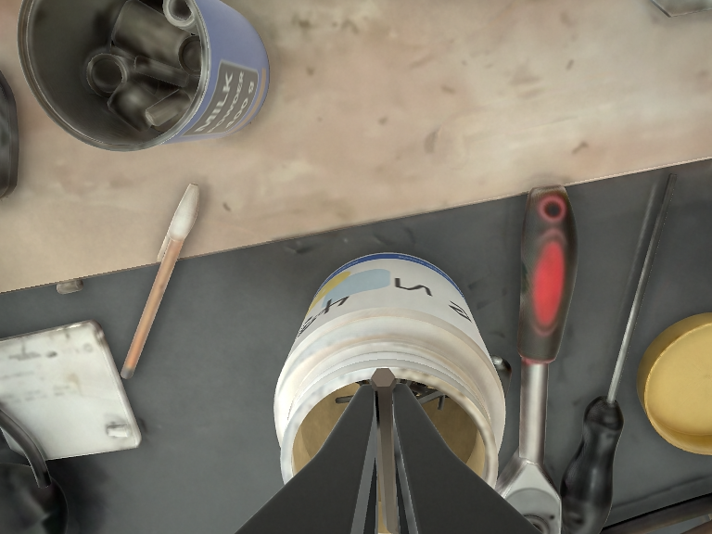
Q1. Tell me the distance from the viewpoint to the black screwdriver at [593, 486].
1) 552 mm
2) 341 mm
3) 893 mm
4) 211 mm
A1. 2)

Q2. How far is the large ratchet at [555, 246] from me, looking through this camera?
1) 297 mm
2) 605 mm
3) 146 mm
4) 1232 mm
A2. 1)

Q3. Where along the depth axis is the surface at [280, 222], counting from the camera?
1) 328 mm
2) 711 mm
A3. 1)

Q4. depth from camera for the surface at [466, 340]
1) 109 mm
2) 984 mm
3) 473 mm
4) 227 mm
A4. 4)

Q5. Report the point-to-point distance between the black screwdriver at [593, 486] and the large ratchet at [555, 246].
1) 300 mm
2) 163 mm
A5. 2)

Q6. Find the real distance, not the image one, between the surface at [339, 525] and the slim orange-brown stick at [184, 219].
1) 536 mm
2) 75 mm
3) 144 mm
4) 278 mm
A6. 4)

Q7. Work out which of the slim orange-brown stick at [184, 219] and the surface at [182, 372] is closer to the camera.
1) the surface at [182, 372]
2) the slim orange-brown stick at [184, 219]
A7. 2)

